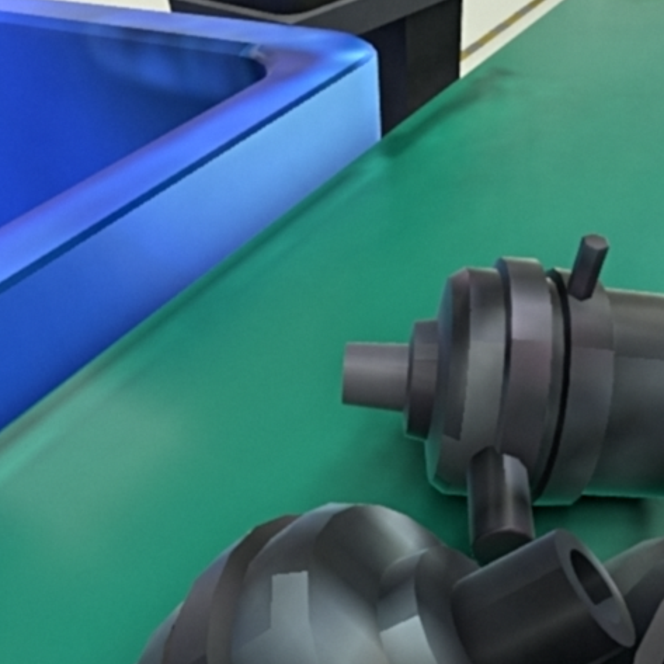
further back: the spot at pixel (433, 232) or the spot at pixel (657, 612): spot at pixel (433, 232)
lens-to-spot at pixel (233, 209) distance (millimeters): 160
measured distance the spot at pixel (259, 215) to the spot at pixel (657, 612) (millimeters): 139
